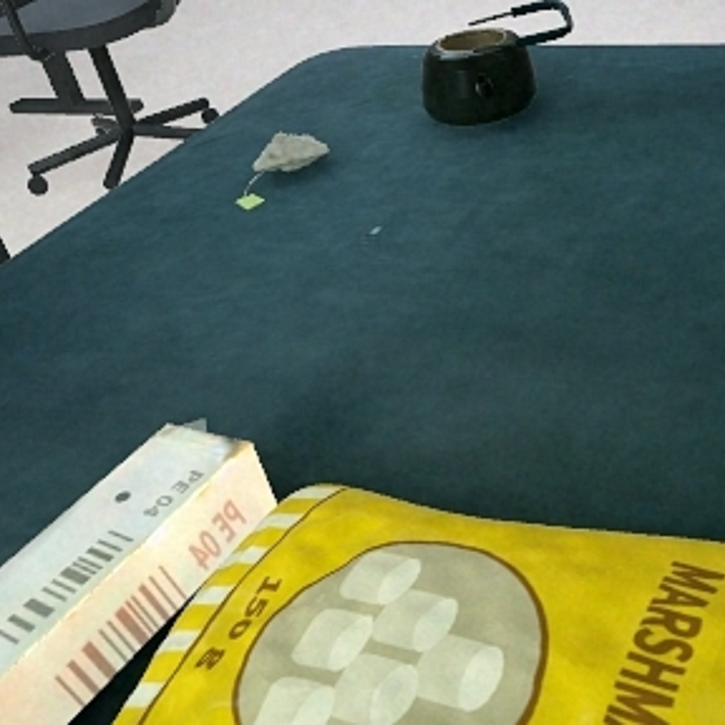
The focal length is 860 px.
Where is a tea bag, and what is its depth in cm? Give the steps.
Location: (278, 154)
Endpoints: (259, 156), (326, 146)
Span in pixels = √((326 - 259)² + (156 - 146)²) = 68 px
Real span ≈ 4.9 cm
Distance = focal length × real span / span in pixels = 860 × 4.9 / 68 = 62.0 cm
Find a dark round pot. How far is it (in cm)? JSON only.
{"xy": [502, 79], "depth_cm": 65.1}
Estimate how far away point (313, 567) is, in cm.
29.8
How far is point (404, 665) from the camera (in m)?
0.253
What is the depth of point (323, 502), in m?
0.334
